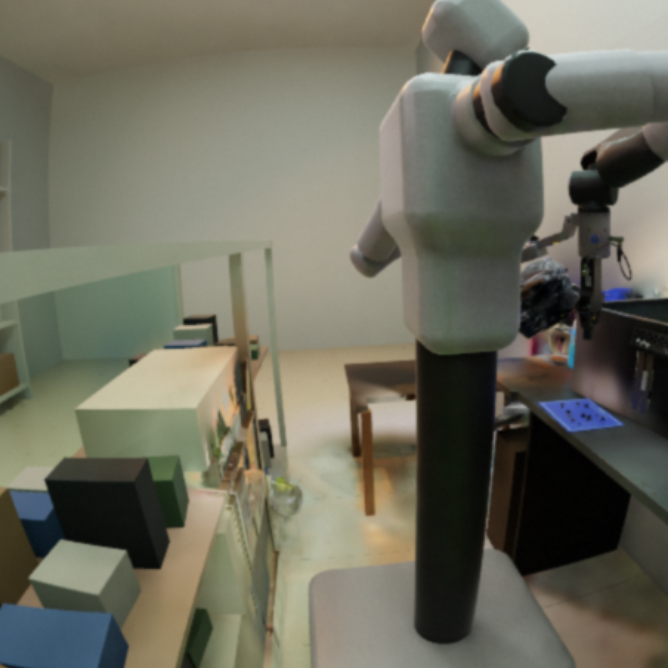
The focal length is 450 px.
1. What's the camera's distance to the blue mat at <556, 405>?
77.7 centimeters.
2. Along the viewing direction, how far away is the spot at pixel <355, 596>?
92.7 centimeters.
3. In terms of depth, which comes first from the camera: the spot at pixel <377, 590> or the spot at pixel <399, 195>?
The spot at pixel <399, 195>.
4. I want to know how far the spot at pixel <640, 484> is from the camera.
48.0 centimeters.
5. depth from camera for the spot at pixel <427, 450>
68.4 centimeters.
